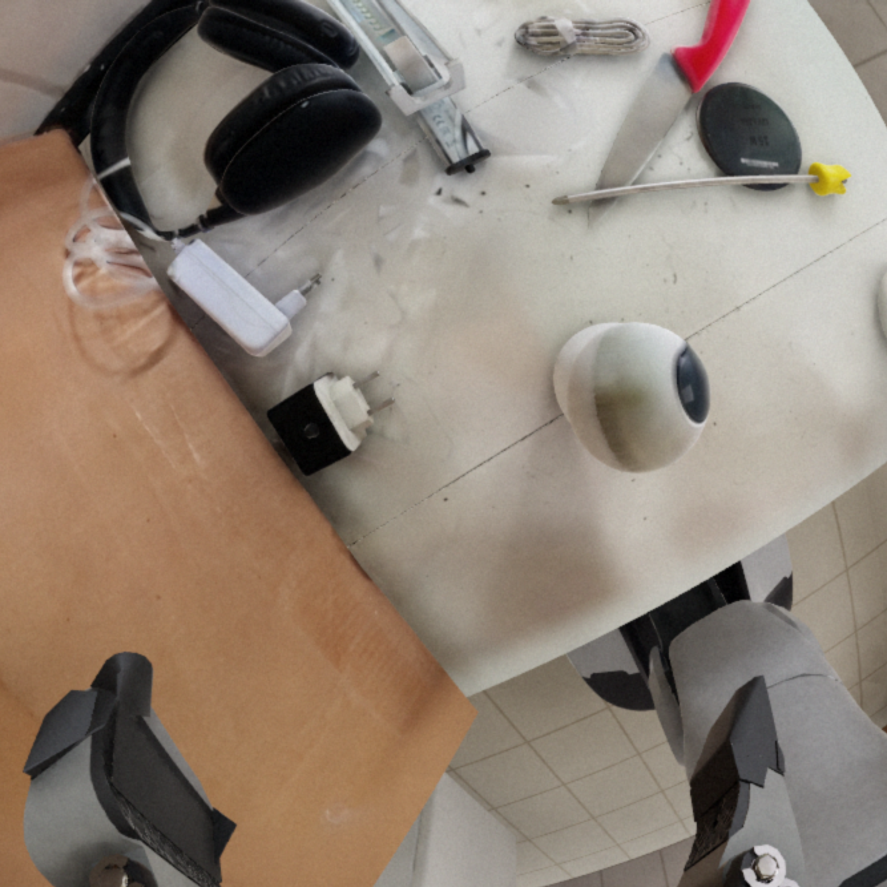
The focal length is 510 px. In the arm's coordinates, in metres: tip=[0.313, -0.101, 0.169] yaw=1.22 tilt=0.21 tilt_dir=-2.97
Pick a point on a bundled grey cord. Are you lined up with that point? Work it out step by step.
Bundled grey cord: pixel (601, 37)
Where the gripper would land: (472, 414)
Error right in the image ≈ 0.084 m
Error up in the image ≈ 0.272 m
Image right, in the arm's axes = (cos(yaw), sin(yaw)) = (cos(1.22), sin(1.22)) = (0.344, 0.939)
Image up, in the arm's axes = (-sin(yaw), cos(yaw)) = (-0.939, 0.344)
Move = error right × image right + error up × image up = 0.084 × (0.344, 0.939) + 0.272 × (-0.939, 0.344) = (-0.227, 0.172) m
Target = tip + move = (0.313, -0.101) + (-0.227, 0.172) = (0.086, 0.071) m
Length of the move = √((-0.227)² + 0.172²) = 0.285 m
Lined up (within 0.02 m)? 0.285 ≥ 0.02, so no
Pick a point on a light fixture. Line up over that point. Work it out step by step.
Light fixture: pixel (416, 69)
Where the gripper would land: (472, 414)
Error right in the image ≈ -0.034 m
Error up in the image ≈ 0.228 m
Image right, in the arm's axes = (cos(yaw), sin(yaw)) = (cos(1.22), sin(1.22)) = (0.344, 0.939)
Image up, in the arm's axes = (-sin(yaw), cos(yaw)) = (-0.939, 0.344)
Move = error right × image right + error up × image up = -0.034 × (0.344, 0.939) + 0.228 × (-0.939, 0.344) = (-0.226, 0.047) m
Target = tip + move = (0.313, -0.101) + (-0.226, 0.047) = (0.087, -0.054) m
Length of the move = √((-0.226)² + 0.047²) = 0.231 m
Lined up before moving (within 0.02 m)? 0.231 ≥ 0.02, so no
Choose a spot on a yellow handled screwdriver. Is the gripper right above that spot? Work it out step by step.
Yellow handled screwdriver: pixel (831, 184)
Where the gripper would land: (472, 414)
Error right in the image ≈ 0.255 m
Error up in the image ≈ 0.199 m
Image right, in the arm's axes = (cos(yaw), sin(yaw)) = (cos(1.22), sin(1.22)) = (0.344, 0.939)
Image up, in the arm's axes = (-sin(yaw), cos(yaw)) = (-0.939, 0.344)
Move = error right × image right + error up × image up = 0.255 × (0.344, 0.939) + 0.199 × (-0.939, 0.344) = (-0.099, 0.308) m
Target = tip + move = (0.313, -0.101) + (-0.099, 0.308) = (0.214, 0.207) m
Length of the move = √((-0.099)² + 0.308²) = 0.324 m
Lined up (within 0.02 m)? 0.324 ≥ 0.02, so no
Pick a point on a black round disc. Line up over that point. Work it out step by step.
Black round disc: pixel (750, 132)
Where the gripper would land: (472, 414)
Error right in the image ≈ 0.194 m
Error up in the image ≈ 0.226 m
Image right, in the arm's axes = (cos(yaw), sin(yaw)) = (cos(1.22), sin(1.22)) = (0.344, 0.939)
Image up, in the arm's axes = (-sin(yaw), cos(yaw)) = (-0.939, 0.344)
Move = error right × image right + error up × image up = 0.194 × (0.344, 0.939) + 0.226 × (-0.939, 0.344) = (-0.145, 0.260) m
Target = tip + move = (0.313, -0.101) + (-0.145, 0.260) = (0.168, 0.159) m
Length of the move = √((-0.145)² + 0.260²) = 0.298 m
Lined up before moving (within 0.02 m)? 0.298 ≥ 0.02, so no
